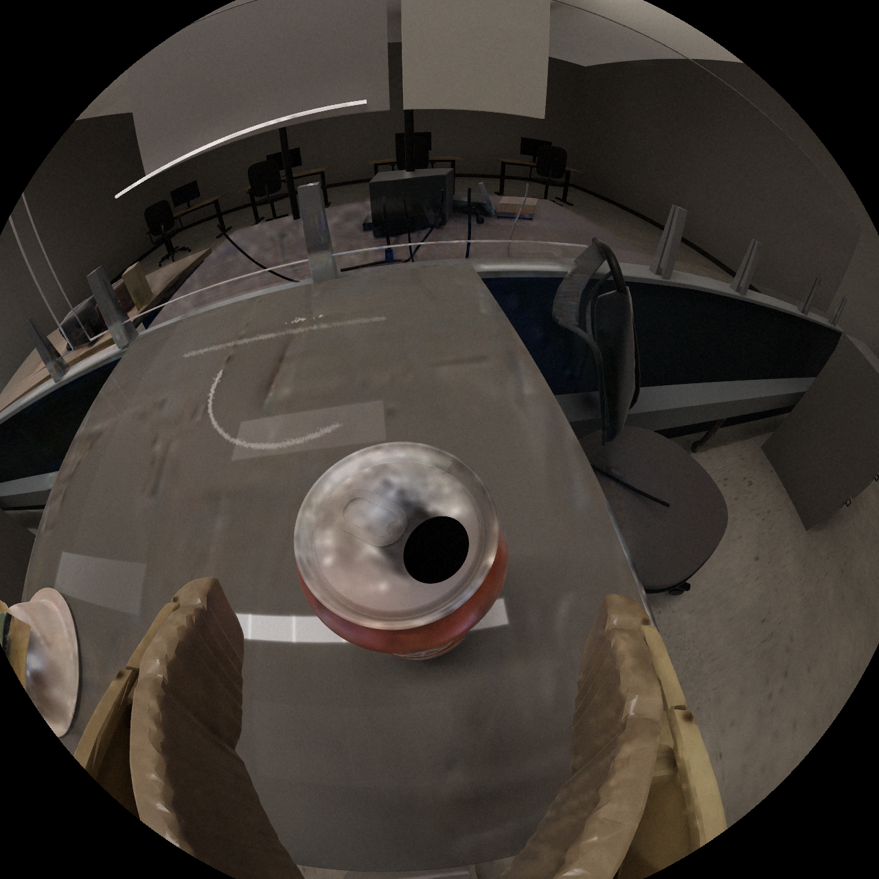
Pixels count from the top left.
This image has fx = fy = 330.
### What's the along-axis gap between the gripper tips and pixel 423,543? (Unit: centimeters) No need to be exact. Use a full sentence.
Pixel 423,543 lies ahead of the gripper tips, along the gripper axis, by 7 centimeters.

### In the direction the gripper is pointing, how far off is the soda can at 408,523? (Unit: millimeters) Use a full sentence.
Along the tool axis, the soda can at 408,523 sits beyond the tool tip by 6 millimeters.

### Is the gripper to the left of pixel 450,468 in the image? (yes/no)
Yes.

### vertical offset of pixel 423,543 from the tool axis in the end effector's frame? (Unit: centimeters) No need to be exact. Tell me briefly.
Move 3 centimeters down.

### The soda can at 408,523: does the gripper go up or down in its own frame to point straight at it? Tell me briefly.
Move the gripper up.

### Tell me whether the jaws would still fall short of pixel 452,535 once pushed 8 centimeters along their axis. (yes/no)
No.

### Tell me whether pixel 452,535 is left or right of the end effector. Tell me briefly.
Relative to my fingers, pixel 452,535 is on my right.

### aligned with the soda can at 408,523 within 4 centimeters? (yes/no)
Yes.

